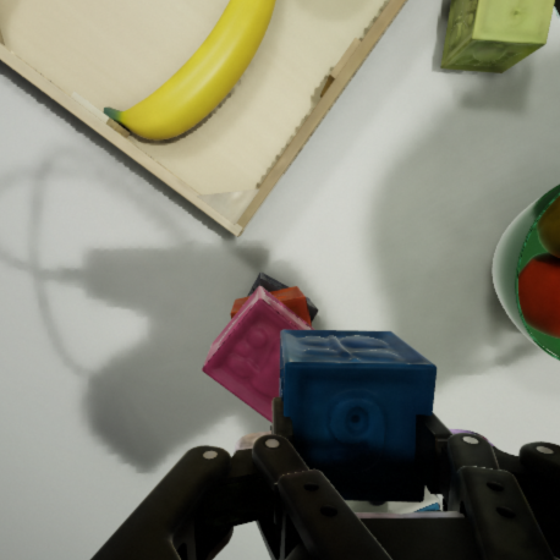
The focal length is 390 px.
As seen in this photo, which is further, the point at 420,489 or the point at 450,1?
the point at 450,1

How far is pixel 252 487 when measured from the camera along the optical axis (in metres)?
0.11

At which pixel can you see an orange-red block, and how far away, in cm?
(296, 295), 28.5 cm

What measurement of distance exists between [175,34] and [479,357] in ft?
1.31

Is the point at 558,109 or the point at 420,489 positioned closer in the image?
the point at 420,489

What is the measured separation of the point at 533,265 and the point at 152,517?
13.89 inches

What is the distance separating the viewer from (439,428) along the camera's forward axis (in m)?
0.13

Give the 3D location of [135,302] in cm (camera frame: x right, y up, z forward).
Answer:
(-13.8, -2.3, 36.9)

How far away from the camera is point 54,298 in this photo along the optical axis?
364mm

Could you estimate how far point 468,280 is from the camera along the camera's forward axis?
383 millimetres

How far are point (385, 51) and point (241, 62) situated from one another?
12.5cm

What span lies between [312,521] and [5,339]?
0.40 m

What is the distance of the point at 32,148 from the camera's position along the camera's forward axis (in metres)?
0.35

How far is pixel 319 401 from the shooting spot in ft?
0.46

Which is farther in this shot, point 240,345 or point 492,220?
point 492,220

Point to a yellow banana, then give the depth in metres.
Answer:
(225, 40), 0.309 metres

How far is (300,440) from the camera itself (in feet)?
0.46

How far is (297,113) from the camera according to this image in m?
0.35

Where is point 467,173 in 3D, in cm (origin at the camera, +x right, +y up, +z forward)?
(16.6, 9.2, 37.1)
